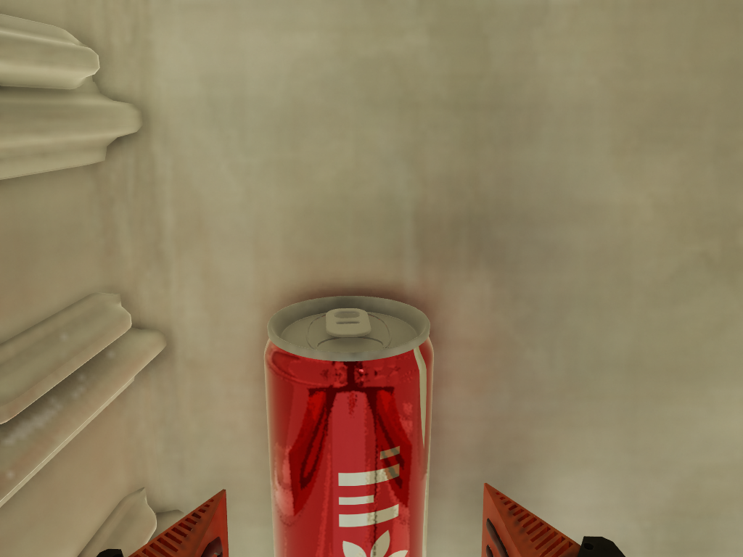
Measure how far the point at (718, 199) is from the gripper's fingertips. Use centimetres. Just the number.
16.8

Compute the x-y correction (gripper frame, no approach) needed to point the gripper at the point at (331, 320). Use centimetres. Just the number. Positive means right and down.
(-0.8, -6.4)

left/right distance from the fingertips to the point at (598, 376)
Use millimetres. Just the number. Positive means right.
+95

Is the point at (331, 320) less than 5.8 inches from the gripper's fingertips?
yes

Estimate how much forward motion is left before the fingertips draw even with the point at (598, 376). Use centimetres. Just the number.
3.9

